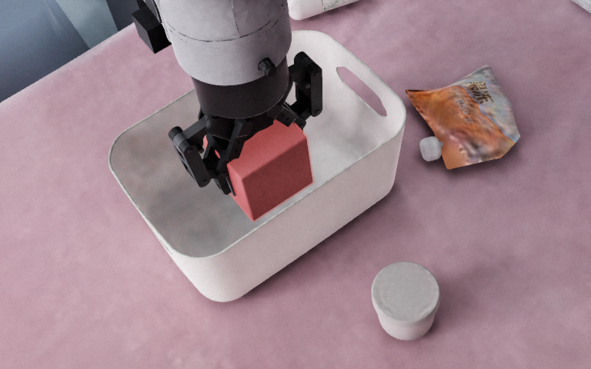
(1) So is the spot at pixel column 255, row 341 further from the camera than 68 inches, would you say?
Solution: no
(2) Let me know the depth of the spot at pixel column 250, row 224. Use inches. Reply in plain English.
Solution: Roughly 30.5 inches.
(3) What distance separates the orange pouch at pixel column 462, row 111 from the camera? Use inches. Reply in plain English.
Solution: Looks like 30.9 inches.
